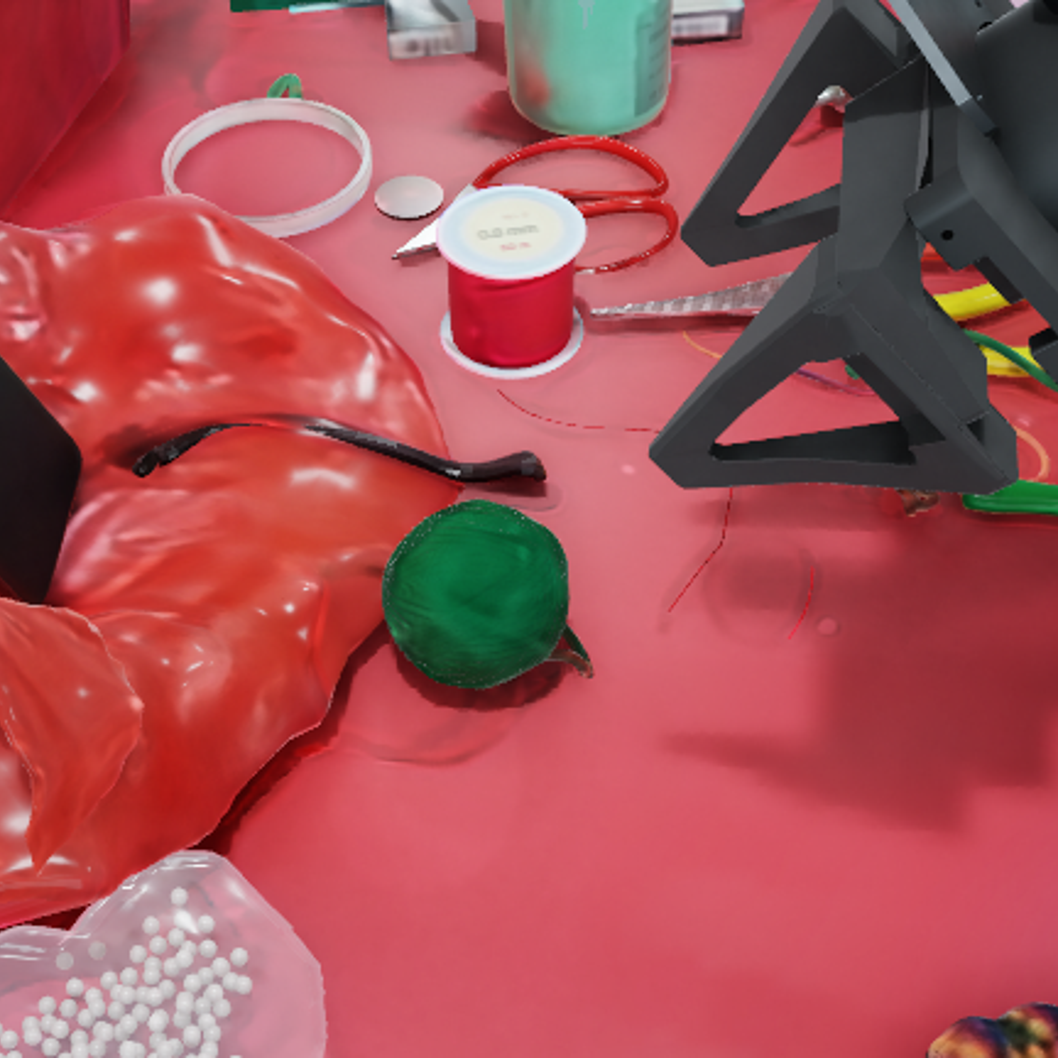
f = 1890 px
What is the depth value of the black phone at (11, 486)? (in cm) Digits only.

60.3

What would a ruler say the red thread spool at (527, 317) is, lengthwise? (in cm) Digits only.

6.8

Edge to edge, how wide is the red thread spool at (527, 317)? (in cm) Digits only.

4.3

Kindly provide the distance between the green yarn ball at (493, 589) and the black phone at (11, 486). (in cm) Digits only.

16.4

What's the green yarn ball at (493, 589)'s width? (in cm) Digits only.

5.5

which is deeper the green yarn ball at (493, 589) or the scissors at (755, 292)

scissors

